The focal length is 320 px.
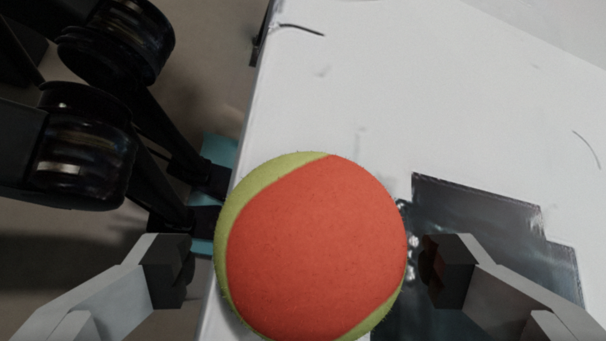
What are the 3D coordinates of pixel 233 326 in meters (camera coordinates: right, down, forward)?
(-0.028, 0.063, 0.130)

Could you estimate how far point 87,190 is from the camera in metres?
0.321

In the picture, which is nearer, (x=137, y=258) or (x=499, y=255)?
(x=137, y=258)

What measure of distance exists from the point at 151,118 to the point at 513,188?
1.571 feet

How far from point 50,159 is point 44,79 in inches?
27.36

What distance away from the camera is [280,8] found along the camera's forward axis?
18.6 cm

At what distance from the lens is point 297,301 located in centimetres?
8.4

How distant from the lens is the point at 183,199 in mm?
860

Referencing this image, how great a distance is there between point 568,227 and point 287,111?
0.203 metres

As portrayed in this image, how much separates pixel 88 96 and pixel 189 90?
0.635m

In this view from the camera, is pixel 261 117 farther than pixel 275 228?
Yes

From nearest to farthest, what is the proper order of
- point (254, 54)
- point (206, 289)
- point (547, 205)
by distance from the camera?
point (206, 289)
point (547, 205)
point (254, 54)

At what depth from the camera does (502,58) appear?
0.249 metres

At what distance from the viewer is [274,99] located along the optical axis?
167 millimetres

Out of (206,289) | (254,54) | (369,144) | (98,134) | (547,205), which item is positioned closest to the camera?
(206,289)

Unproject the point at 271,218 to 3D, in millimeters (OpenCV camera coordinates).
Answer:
(-9, 13, 88)

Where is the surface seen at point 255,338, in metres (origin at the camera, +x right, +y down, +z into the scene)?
(-0.020, 0.068, 0.132)

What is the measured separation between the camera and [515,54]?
256 mm

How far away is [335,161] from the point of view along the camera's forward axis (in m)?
0.103

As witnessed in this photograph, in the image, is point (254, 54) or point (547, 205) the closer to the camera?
point (547, 205)

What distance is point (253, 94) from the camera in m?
0.168

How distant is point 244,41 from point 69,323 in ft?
3.650

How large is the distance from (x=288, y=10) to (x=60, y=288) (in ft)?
2.716
